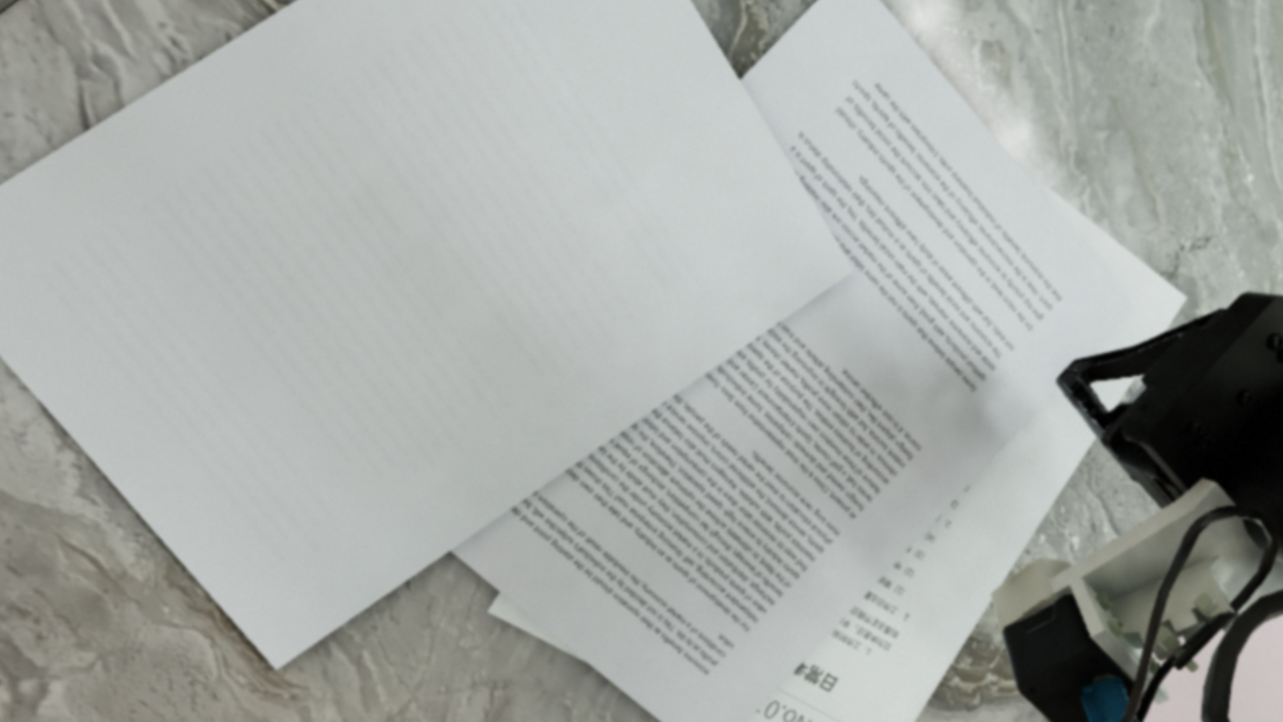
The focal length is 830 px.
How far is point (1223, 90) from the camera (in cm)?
39.8
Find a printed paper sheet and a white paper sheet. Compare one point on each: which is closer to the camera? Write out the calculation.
Printed paper sheet: at (851, 402), depth ≈ 37.7 cm
White paper sheet: at (462, 176), depth ≈ 33.1 cm
Comparison: 33.1 < 37.7
Closer to the camera: white paper sheet
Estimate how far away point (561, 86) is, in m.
0.33
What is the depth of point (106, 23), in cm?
30.3
